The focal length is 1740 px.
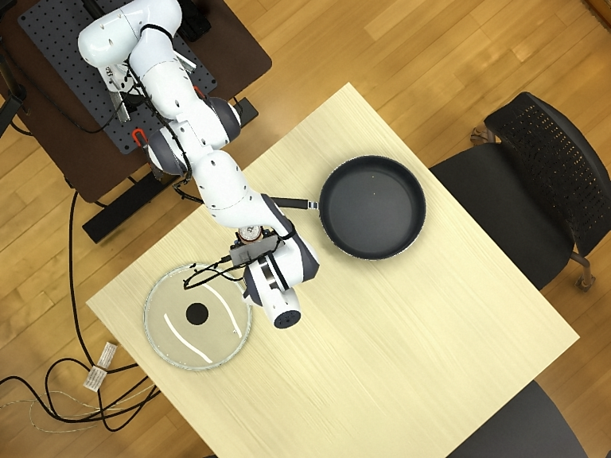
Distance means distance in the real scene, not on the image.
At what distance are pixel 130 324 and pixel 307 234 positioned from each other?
512mm

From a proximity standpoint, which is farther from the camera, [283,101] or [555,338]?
[283,101]

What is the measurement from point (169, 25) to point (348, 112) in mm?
728

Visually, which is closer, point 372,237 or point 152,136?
point 152,136

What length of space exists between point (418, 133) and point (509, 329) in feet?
3.280

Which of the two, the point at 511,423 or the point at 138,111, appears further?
the point at 511,423

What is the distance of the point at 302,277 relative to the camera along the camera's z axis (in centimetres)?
408.8

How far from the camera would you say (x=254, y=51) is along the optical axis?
14.706 ft

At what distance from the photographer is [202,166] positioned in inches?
153.18

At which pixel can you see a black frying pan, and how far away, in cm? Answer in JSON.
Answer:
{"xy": [386, 214], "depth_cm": 455.1}

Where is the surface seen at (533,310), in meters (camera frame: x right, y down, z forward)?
(0.591, 0.212, 4.522)

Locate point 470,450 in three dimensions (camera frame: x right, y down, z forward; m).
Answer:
(0.447, 0.600, 4.722)

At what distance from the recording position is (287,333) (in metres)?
4.483

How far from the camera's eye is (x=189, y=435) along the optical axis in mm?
5124

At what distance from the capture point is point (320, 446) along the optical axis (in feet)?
14.538

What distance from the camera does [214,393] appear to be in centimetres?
444.5

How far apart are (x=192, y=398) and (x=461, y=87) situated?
1478mm

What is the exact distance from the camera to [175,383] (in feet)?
14.587
